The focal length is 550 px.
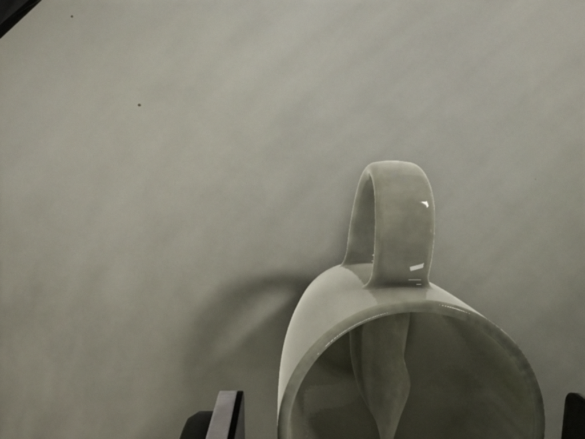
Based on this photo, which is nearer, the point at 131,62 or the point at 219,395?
the point at 219,395

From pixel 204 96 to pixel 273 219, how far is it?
0.195 feet

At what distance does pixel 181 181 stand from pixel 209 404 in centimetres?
10.0

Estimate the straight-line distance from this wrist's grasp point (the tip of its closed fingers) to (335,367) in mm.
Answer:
79

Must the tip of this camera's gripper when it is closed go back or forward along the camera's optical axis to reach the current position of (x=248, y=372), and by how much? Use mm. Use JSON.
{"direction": "forward", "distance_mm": 85}

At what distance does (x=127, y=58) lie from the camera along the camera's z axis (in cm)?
22.9

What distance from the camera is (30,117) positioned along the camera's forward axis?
9.07 inches

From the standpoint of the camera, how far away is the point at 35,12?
0.740 feet

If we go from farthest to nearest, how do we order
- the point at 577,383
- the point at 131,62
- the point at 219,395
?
the point at 577,383 → the point at 131,62 → the point at 219,395

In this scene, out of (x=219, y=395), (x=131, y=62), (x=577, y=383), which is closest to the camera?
(x=219, y=395)

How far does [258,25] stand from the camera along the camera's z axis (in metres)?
0.229

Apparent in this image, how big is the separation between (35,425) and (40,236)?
0.085 metres

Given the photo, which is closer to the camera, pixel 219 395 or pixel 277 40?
pixel 219 395

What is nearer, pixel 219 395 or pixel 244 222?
pixel 219 395

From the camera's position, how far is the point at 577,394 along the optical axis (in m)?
0.143

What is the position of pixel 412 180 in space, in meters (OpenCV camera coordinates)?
(0.033, -0.011, 0.153)

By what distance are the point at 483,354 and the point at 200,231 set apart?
125 mm

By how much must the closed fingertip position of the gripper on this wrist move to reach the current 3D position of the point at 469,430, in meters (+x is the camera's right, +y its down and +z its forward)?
(0.028, 0.014, 0.015)

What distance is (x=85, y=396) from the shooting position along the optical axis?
0.245 metres

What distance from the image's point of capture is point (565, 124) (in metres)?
0.239

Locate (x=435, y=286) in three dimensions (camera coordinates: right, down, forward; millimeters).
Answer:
(43, 20, 167)

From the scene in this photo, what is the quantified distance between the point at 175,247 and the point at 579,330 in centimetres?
18.5

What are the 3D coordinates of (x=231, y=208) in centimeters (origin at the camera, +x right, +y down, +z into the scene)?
(-2.6, -0.5, 23.8)

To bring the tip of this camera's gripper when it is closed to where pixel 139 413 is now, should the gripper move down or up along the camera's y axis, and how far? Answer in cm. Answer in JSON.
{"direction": "down", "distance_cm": 3.3}

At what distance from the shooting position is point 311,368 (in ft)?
0.739

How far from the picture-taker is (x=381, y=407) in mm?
175

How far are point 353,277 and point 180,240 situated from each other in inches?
3.62
